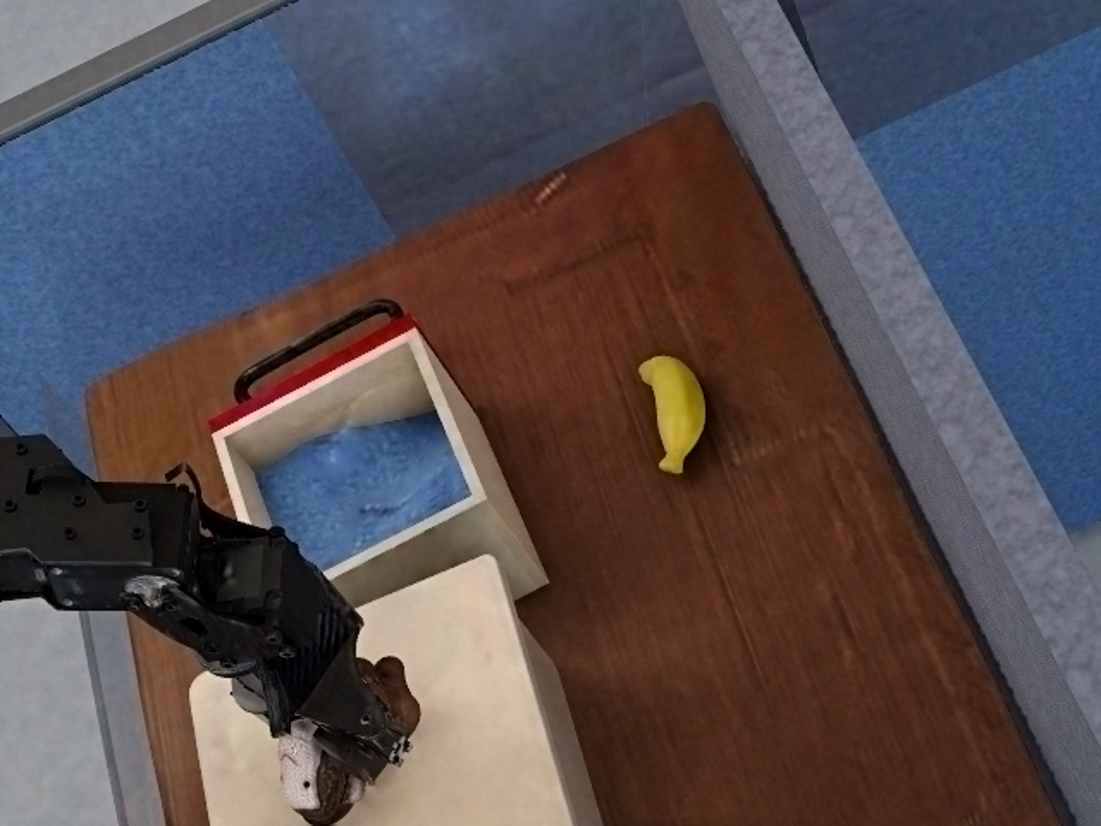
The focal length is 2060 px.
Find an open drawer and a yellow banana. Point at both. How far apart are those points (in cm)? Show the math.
Open drawer: pixel (415, 379), depth ≈ 102.7 cm
Yellow banana: pixel (675, 391), depth ≈ 101.3 cm
Difference in the image plane ≈ 12.9 cm
Depth difference = 102.7 - 101.3 = 1.4 cm
Total distance = √(difference in the image plane² + depth difference²) = √(12.9² + 1.4²) = 13.0 cm
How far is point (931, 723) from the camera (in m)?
0.902
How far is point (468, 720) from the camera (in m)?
0.862
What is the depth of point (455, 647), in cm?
88.3
